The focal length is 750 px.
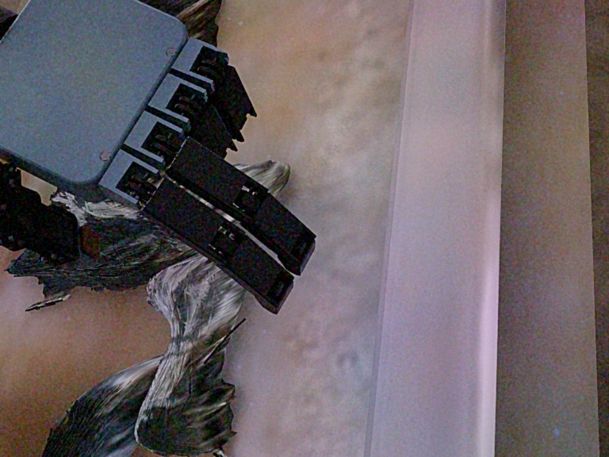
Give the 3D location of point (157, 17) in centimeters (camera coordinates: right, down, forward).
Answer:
(-8.0, -11.4, 40.4)

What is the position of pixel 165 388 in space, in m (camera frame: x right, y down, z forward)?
(-0.096, 0.111, 0.517)

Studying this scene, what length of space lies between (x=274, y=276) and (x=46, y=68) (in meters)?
0.165

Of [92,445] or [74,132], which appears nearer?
[74,132]

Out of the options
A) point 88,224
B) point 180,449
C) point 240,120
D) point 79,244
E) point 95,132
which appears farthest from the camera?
point 88,224

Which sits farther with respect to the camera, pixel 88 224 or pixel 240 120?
pixel 88 224

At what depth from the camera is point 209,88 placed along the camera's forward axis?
40.0 centimetres

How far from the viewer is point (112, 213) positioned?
0.570 m

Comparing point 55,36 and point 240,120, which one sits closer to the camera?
point 55,36

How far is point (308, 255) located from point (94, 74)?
15.9 cm

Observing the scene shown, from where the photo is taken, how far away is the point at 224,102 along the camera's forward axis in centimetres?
41.3

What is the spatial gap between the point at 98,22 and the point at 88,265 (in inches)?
6.39

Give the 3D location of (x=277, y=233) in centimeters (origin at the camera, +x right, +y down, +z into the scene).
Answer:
(-1.5, 0.3, 41.5)

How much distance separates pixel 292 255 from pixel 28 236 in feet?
0.496

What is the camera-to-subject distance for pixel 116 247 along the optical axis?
573 millimetres

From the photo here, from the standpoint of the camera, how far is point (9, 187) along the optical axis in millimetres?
386

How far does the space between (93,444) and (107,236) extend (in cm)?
16.3

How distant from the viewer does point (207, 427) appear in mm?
515

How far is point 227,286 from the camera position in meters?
0.546

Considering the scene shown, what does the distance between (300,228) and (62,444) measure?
23.2 centimetres

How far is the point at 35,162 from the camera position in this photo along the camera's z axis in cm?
37.9

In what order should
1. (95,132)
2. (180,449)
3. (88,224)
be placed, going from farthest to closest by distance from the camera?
(88,224), (180,449), (95,132)

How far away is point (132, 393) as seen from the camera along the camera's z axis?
517 millimetres
